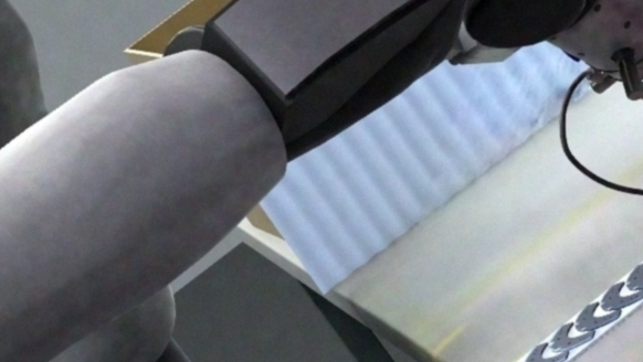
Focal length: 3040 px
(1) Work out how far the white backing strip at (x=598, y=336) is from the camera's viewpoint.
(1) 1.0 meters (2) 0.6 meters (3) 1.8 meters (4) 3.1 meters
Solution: 3
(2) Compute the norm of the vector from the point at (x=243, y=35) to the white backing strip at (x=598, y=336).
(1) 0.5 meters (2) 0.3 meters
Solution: 1
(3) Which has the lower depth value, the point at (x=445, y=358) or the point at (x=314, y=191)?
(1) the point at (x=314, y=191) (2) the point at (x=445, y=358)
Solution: 2
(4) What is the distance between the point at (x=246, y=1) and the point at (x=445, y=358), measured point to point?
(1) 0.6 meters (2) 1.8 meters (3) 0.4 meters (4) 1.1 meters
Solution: 1
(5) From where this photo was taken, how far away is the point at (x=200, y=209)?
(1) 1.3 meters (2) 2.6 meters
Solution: 1
